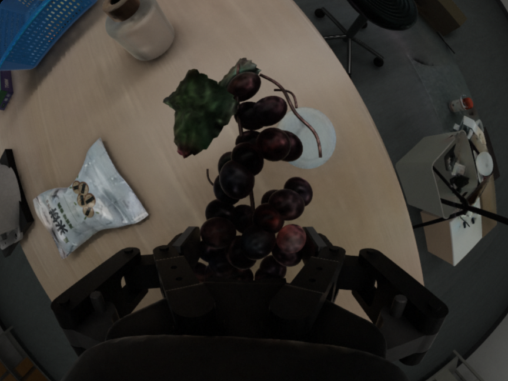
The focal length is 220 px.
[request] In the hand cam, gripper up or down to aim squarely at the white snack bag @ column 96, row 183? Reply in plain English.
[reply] In the picture, up.
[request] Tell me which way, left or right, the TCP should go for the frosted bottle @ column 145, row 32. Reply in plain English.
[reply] That's left.
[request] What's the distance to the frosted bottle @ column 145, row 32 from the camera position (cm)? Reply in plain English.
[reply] Depth: 18.1 centimeters.
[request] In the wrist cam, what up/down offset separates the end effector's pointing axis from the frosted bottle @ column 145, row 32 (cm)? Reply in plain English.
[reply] Offset is 20.8 centimeters up.
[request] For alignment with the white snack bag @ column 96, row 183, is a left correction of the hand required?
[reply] Yes
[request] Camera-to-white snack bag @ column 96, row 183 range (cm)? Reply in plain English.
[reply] The camera is 25.1 centimeters from the white snack bag @ column 96, row 183.
